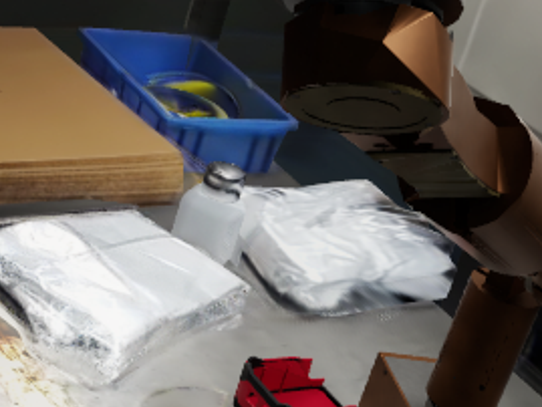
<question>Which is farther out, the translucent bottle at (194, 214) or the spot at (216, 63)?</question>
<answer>the spot at (216, 63)</answer>
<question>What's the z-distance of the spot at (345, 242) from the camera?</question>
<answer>138 centimetres</answer>
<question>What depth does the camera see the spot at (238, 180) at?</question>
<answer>133 centimetres</answer>
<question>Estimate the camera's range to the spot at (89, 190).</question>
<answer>139 centimetres</answer>
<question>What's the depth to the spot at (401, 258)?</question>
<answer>140 centimetres</answer>
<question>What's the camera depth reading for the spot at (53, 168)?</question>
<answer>136 centimetres</answer>
